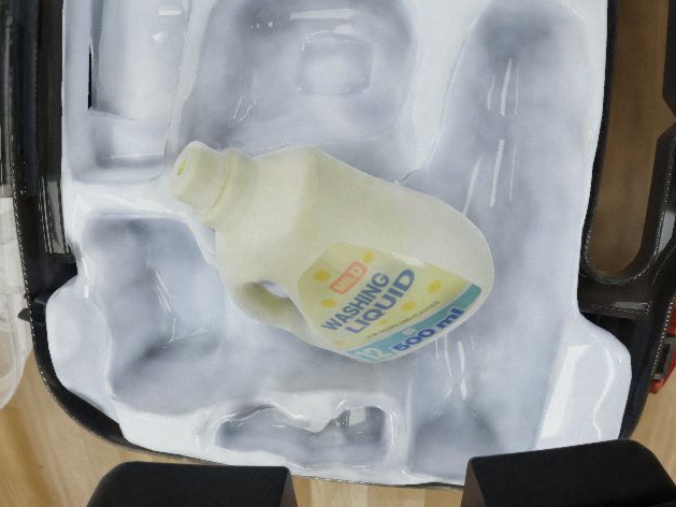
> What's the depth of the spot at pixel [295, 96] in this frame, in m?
0.174m
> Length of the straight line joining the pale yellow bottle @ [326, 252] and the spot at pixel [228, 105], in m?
0.070m
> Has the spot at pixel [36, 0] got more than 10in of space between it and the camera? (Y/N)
N
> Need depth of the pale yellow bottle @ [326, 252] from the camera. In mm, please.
133mm
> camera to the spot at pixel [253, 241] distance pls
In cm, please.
13.0cm
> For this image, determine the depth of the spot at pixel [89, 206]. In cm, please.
16.7cm
